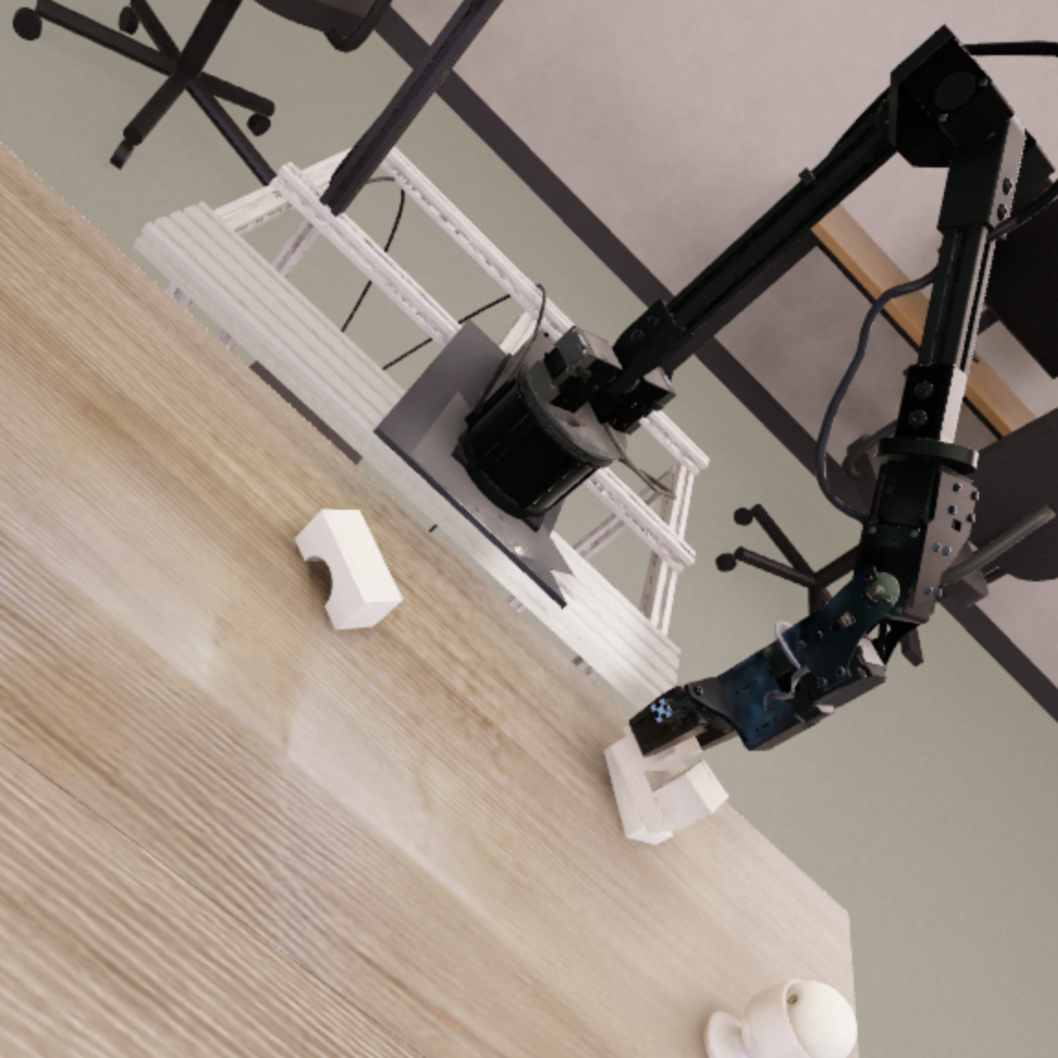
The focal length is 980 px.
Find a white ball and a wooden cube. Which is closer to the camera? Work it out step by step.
White ball: pixel (825, 1025), depth ≈ 50.7 cm
Wooden cube: pixel (696, 782), depth ≈ 58.9 cm
Compare the depths: 50.7 < 58.9
Closer: white ball
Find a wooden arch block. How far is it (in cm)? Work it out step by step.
Location: (359, 580)
Edges: (320, 510), (373, 625)
Size in pixels = √((373 − 320)² + (625 − 510)²) = 127 px
True size ≈ 7.3 cm
Depth = focal length × true size / size in pixels = 980 × 7.3 / 127 = 56.3 cm
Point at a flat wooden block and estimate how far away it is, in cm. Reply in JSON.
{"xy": [650, 781], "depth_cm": 61.0}
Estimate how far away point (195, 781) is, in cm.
43.6
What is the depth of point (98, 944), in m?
0.237
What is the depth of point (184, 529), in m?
0.519
